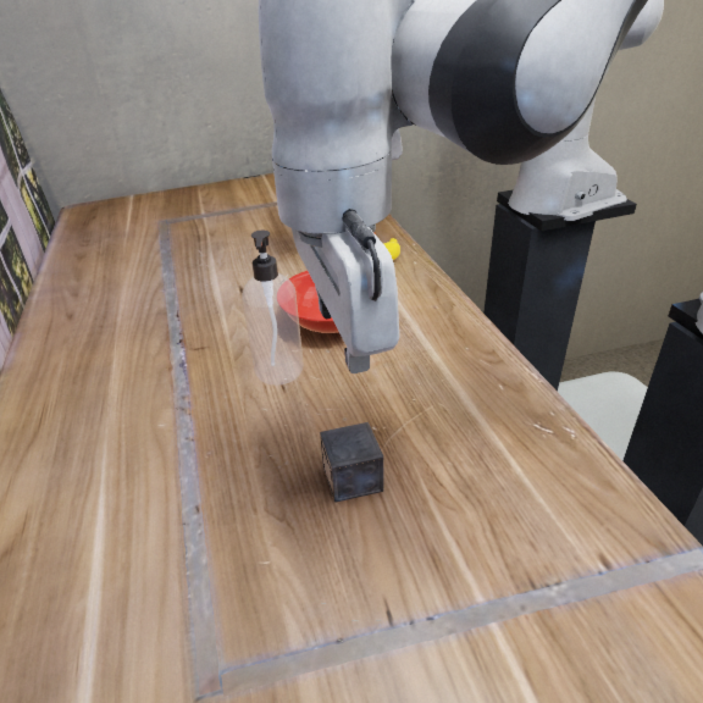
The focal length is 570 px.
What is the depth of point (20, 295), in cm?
104.7
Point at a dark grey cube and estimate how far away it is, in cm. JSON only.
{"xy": [365, 466], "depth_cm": 58.3}
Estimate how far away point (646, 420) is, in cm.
90.5
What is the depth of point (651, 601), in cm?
48.9
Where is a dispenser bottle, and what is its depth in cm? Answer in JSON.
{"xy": [275, 354], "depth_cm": 73.7}
